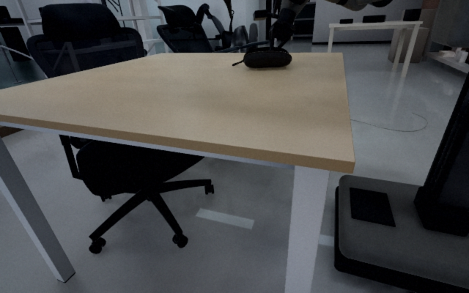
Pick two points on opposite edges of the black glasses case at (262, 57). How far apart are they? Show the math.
Actual size ~ 16.3 cm
Edges: (243, 58), (291, 56)
Size in pixels = sqrt((291 - 243)**2 + (58 - 56)**2) = 48 px
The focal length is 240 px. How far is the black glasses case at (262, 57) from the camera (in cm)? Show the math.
Distance from the camera = focal length * actual size / size in pixels = 240 * 16.3 / 48 = 81.5 cm
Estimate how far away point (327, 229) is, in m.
1.146
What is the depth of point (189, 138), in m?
0.373
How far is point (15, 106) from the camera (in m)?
0.577
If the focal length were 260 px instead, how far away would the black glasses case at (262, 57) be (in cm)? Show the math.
Distance from the camera = focal length * actual size / size in pixels = 260 * 16.3 / 48 = 88.3 cm
